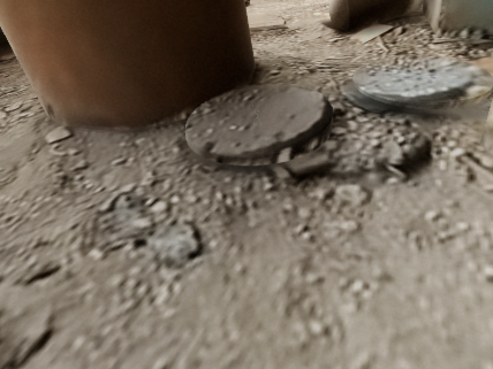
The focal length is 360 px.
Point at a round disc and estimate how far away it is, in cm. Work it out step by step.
Pixel: (272, 122)
Endpoints: (185, 124), (331, 124)
Size in the image = 331 - 185 = 146 px
Physical size ≈ 8.4 cm
Distance = focal length · physical size / size in the image = 360 · 8.4 / 146 = 20.7 cm
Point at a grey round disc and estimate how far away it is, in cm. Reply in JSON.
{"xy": [429, 92], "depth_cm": 21.0}
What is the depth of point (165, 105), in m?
0.230
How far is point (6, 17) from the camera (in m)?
0.208
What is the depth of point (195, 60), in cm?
22.6
